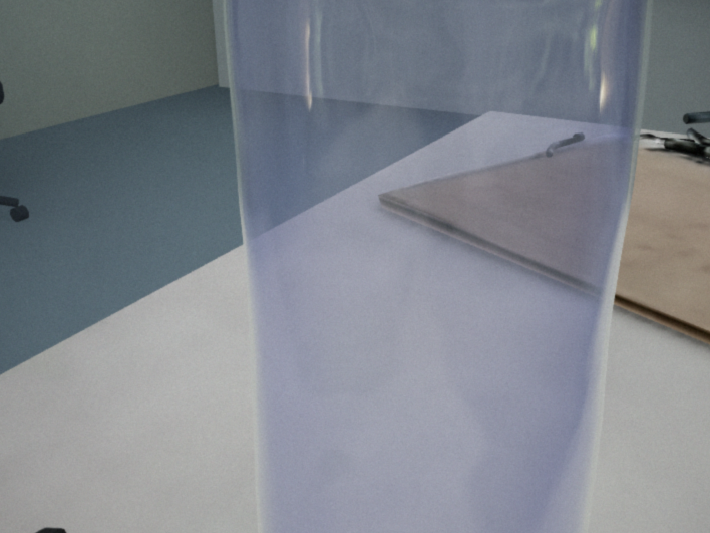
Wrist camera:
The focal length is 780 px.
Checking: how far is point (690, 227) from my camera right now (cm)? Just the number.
50.6
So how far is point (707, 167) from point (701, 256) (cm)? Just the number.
20.2
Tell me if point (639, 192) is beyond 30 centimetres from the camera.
Yes.
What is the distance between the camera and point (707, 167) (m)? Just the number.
0.631
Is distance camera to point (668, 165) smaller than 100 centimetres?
Yes.
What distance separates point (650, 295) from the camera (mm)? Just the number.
409
